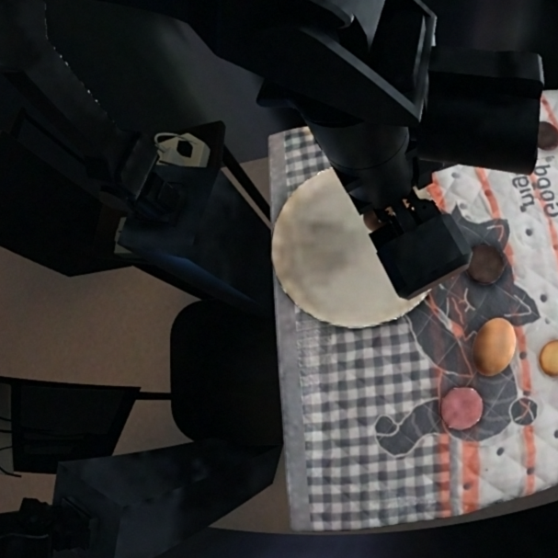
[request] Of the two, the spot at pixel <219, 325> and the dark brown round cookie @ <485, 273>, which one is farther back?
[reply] the spot at pixel <219, 325>
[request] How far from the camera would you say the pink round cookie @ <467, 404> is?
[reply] 33.7 cm
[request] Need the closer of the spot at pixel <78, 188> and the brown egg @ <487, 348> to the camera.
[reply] the brown egg @ <487, 348>
